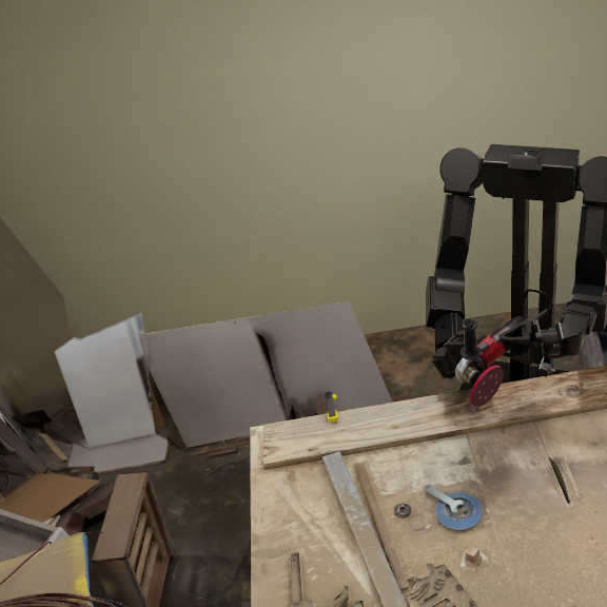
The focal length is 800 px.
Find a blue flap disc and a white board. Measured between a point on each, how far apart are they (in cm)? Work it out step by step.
Blue flap disc: pixel (442, 509), depth ~ 186.5 cm
White board: pixel (119, 383), depth ~ 330.0 cm
Difference in the image plane ~ 127.2 cm
Depth difference = 330.0 - 186.5 = 143.5 cm
Straight-line distance = sqrt(difference in the image plane**2 + depth difference**2) = sqrt(127.2**2 + 143.5**2) = 191.8 cm
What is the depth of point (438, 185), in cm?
352.1
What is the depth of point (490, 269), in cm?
382.6
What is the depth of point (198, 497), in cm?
317.2
